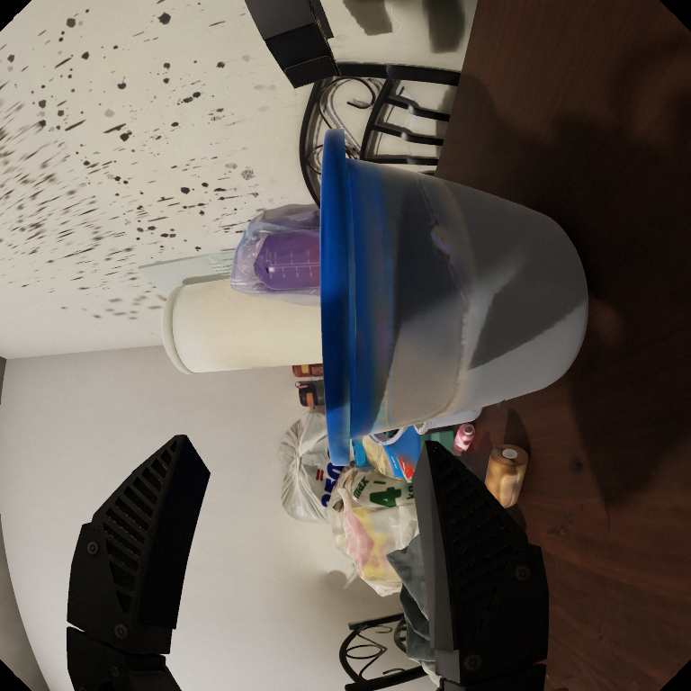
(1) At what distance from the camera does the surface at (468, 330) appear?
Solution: 13.1 cm
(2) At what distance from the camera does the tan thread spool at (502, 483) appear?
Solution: 21.8 cm
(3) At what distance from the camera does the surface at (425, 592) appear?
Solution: 25.9 cm
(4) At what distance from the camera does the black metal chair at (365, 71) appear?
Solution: 27.2 cm
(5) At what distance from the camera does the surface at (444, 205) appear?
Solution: 13.3 cm
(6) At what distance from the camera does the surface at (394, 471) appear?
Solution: 46.3 cm
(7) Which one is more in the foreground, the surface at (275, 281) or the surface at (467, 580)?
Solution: The surface at (467, 580)
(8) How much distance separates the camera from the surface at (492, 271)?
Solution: 13.0 cm
